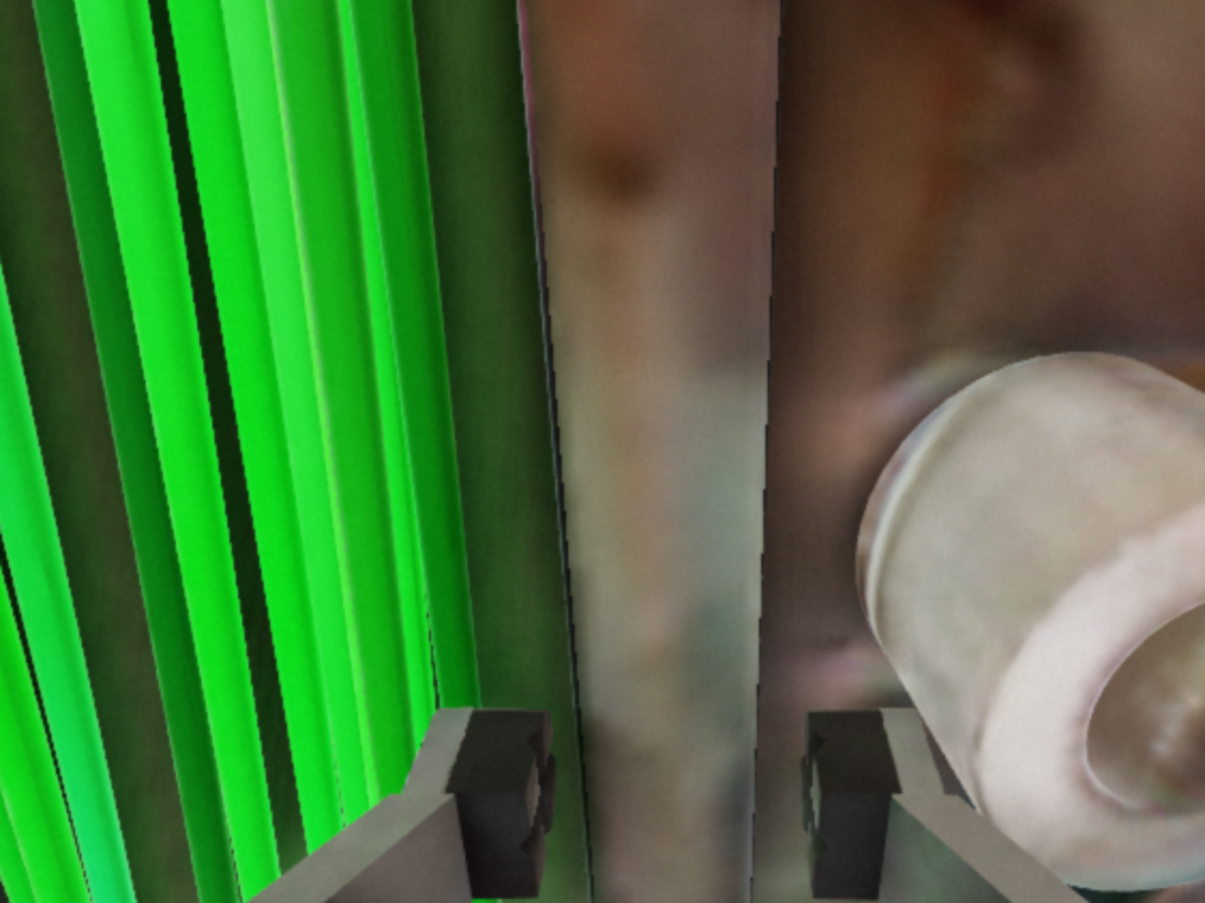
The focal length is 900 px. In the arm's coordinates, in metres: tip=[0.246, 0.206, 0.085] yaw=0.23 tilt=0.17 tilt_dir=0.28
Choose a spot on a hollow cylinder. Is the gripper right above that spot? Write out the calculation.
Hollow cylinder: pixel (1169, 661)
Going straight down, the gripper lands at: (674, 722)
Error right in the image ≈ 0.076 m
Error up in the image ≈ 0.002 m
Image right, in the arm's axes = (cos(yaw), sin(yaw)) = (cos(0.23), sin(0.23)) = (0.974, 0.228)
Image up, in the arm's axes = (-sin(yaw), cos(yaw)) = (-0.228, 0.974)
Move = error right × image right + error up × image up = 0.076 × (0.974, 0.228) + 0.002 × (-0.228, 0.974) = (0.074, 0.019) m
New position = tip + move = (0.246, 0.206) + (0.074, 0.019) = (0.320, 0.225) m
Distance to move = √(0.074² + 0.019²) = 0.076 m
Lined up (within 0.02 m)? 0.076 ≥ 0.02, so no
